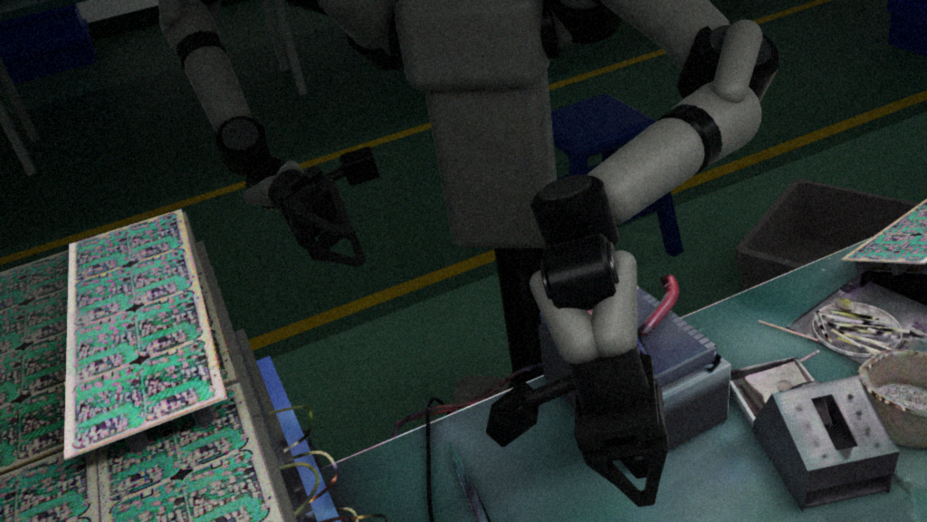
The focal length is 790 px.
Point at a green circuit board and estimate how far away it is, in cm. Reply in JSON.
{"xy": [111, 363], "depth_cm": 55.9}
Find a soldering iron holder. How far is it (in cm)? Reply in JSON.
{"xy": [826, 420], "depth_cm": 76.0}
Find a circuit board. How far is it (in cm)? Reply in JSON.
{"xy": [879, 250], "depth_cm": 93.4}
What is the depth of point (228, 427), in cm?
52.8
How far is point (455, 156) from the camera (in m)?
1.164
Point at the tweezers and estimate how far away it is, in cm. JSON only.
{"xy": [472, 489], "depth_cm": 81.4}
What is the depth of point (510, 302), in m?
1.452
